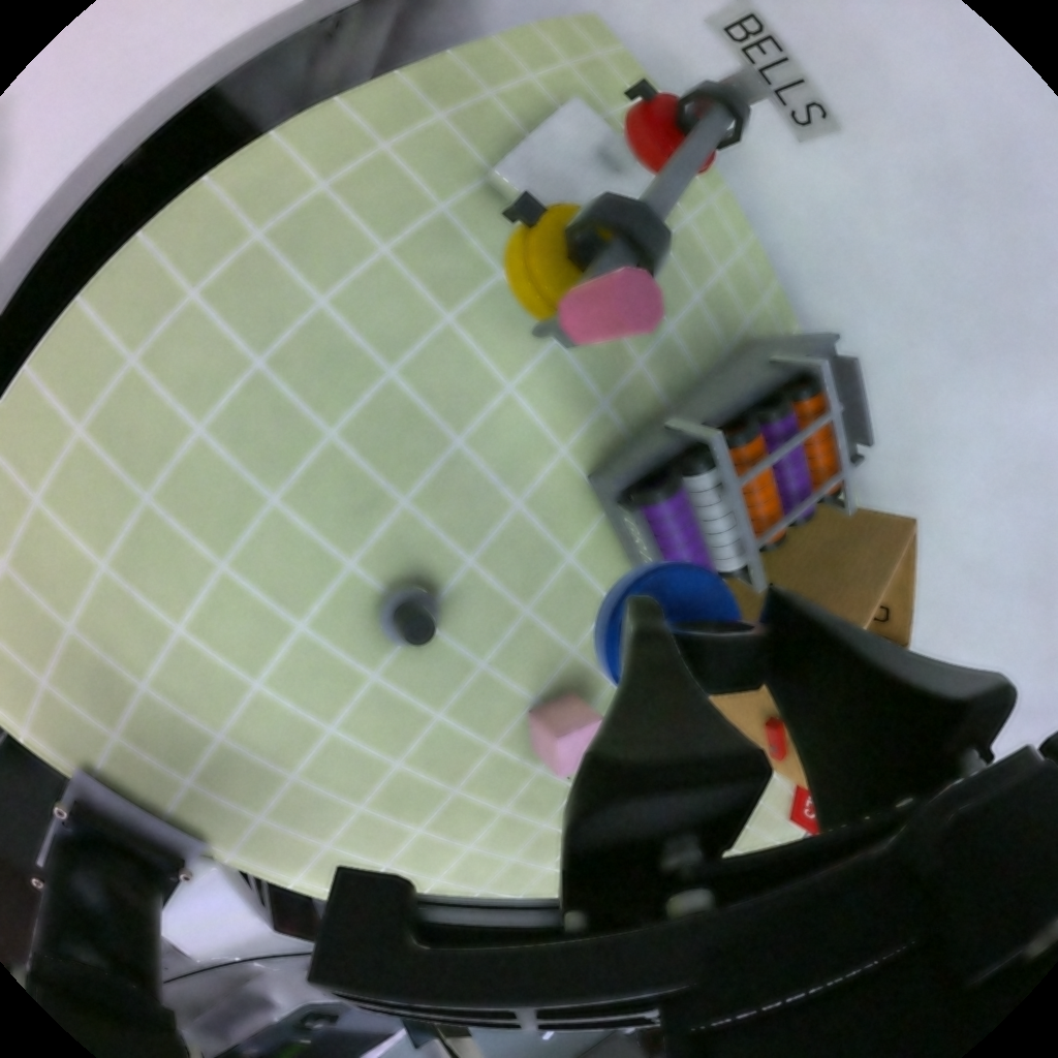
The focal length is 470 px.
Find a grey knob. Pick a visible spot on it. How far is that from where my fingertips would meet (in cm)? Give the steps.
Where the fingertips would meet: at (704, 617), depth ~ 11.8 cm
Grey knob: at (399, 616), depth ~ 20.8 cm
Forward = object depth - fingertip depth = 20.8 - 11.8 = 9.0 cm
Right of the fingertips ~ -10.6 cm
Down from the fingertips ~ 1.6 cm
Distance = sqrt(forward**2 + right**2 + down**2) = sqrt(9.0**2 + (-10.6)**2 + 1.6**2) = 14.0 cm
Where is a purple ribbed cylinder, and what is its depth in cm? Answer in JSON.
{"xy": [685, 531], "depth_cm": 24.5}
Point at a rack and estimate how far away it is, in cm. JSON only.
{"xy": [746, 377], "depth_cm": 26.8}
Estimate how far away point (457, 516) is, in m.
0.233
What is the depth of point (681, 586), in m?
0.129
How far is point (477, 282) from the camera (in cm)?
21.4
